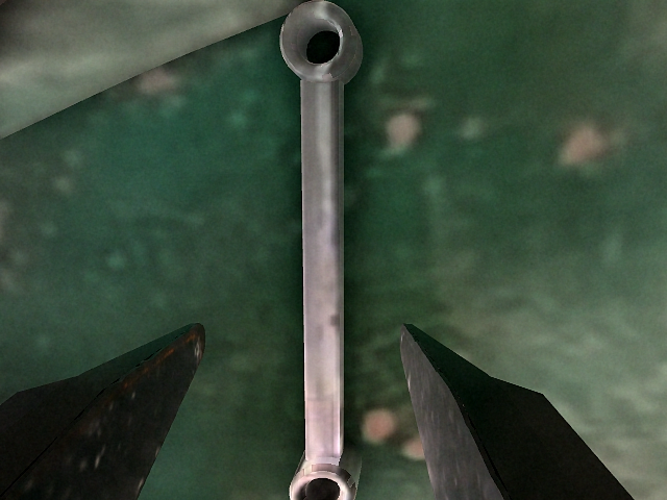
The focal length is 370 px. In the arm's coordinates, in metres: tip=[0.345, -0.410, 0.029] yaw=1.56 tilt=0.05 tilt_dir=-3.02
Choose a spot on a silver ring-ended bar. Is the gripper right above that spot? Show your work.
Silver ring-ended bar: at (324, 270)
Going straight down, the gripper lands at: (308, 307)
Offset right in the picture ≈ 0.005 m
Offset up in the picture ≈ 0.010 m
Picture right, in the arm's axes = (cos(yaw), sin(yaw)) = (cos(1.56), sin(1.56)) = (0.011, 1.000)
Picture up, in the arm's axes = (-sin(yaw), cos(yaw)) = (-1.000, 0.011)
Move = offset right × picture right + offset up × picture up = 0.005 × (0.011, 1.000) + 0.010 × (-1.000, 0.011) = (-0.010, 0.005) m
Target = tip + move = (0.345, -0.410) + (-0.010, 0.005) = (0.335, -0.405) m
Distance to move = √((-0.010)² + 0.005²) = 0.011 m
Lined up (within 0.02 m)? 0.011 < 0.02, so yes
